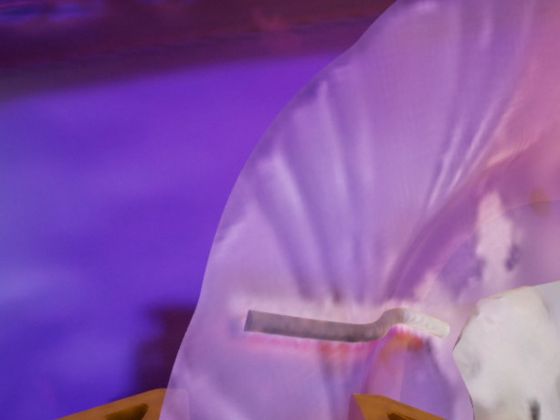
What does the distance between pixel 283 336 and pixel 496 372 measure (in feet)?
0.176

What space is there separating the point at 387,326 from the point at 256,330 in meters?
0.030

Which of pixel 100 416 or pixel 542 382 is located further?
pixel 542 382

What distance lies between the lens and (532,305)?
0.376 feet

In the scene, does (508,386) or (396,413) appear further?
(508,386)

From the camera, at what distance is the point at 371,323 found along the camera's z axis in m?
0.096

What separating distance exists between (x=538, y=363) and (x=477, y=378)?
1.4 cm

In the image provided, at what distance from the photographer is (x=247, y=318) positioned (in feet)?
0.267

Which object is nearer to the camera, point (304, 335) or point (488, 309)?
point (304, 335)

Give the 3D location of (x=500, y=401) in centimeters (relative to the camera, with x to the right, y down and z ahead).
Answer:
(4.6, 4.0, 11.1)

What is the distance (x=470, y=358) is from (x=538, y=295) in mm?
22

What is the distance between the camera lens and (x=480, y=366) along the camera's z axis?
11.0 centimetres

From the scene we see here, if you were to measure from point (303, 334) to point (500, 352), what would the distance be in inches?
2.00

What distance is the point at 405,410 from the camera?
0.081 metres

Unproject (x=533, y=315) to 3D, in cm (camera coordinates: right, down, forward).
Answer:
(5.4, 2.3, 11.4)

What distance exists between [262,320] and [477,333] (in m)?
0.054

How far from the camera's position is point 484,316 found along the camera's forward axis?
0.371ft

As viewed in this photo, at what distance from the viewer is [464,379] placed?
11.2 cm

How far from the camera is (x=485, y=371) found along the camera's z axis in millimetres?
111

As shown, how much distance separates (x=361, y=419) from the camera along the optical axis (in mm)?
81

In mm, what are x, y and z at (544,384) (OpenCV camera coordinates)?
(56, 37, 113)
